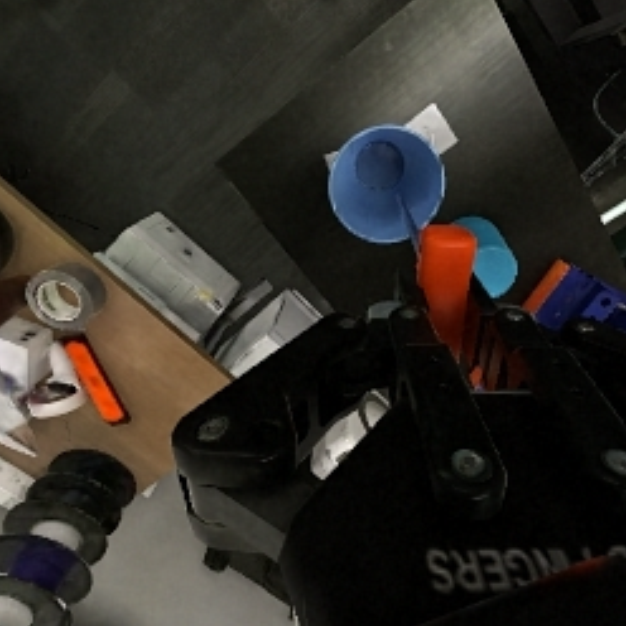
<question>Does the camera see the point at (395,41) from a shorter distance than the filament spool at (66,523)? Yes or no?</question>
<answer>Yes</answer>
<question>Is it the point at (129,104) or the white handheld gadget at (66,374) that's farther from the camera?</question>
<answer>The point at (129,104)</answer>
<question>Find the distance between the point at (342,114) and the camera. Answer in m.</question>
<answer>0.407 metres</answer>
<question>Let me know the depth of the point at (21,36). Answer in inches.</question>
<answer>51.3 inches</answer>
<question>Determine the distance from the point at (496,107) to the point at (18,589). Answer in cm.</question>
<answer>101.6 centimetres</answer>
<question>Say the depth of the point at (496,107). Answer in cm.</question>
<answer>38.3 centimetres</answer>
